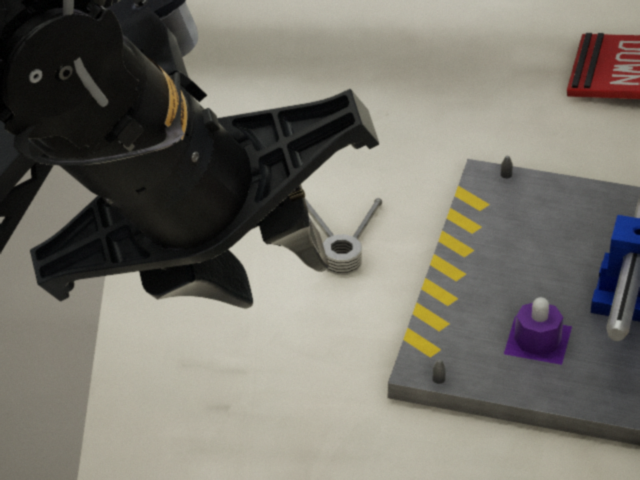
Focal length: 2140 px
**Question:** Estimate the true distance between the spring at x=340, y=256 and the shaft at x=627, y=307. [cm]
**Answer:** 18.1 cm

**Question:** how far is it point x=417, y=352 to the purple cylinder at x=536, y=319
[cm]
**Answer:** 6.7 cm or so.

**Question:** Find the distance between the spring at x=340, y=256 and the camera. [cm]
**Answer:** That's 123.5 cm.

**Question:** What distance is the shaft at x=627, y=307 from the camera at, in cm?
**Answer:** Roughly 114.0 cm from the viewpoint.

